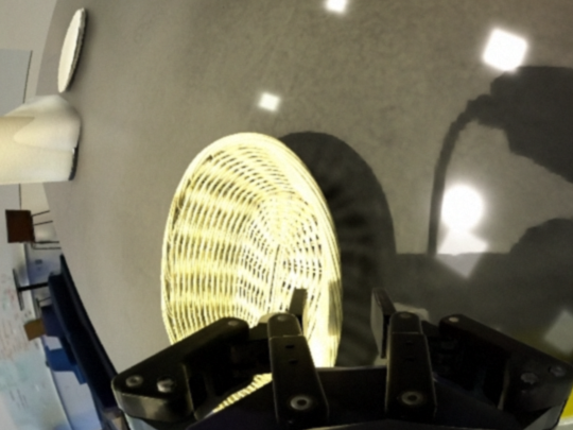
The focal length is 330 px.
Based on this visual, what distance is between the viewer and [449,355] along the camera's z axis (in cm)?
10.6

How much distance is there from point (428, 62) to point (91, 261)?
68.7 cm

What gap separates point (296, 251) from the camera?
227 mm

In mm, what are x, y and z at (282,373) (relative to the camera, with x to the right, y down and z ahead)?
(-2, 41, 79)

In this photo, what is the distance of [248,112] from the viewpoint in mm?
258

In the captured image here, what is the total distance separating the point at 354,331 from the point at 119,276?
0.430 metres

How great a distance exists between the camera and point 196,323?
277 millimetres

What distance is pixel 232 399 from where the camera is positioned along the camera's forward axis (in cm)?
26.0

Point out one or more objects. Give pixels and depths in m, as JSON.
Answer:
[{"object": "pale yellow wicker basket", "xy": [206, 301], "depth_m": 0.278}, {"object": "white paper towel roll", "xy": [28, 151], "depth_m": 0.541}, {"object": "white plate", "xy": [67, 57], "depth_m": 0.728}]

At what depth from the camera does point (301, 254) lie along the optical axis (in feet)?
0.744

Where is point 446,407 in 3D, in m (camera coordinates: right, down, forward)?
(0.039, 0.049, 0.066)

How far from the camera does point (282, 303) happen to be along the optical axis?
0.243 metres

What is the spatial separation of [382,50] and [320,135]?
0.069 m

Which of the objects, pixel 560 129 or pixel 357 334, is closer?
pixel 560 129

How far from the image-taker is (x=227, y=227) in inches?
10.22

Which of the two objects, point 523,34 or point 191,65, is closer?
point 523,34

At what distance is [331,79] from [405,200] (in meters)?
0.094

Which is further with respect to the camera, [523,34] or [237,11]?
[237,11]
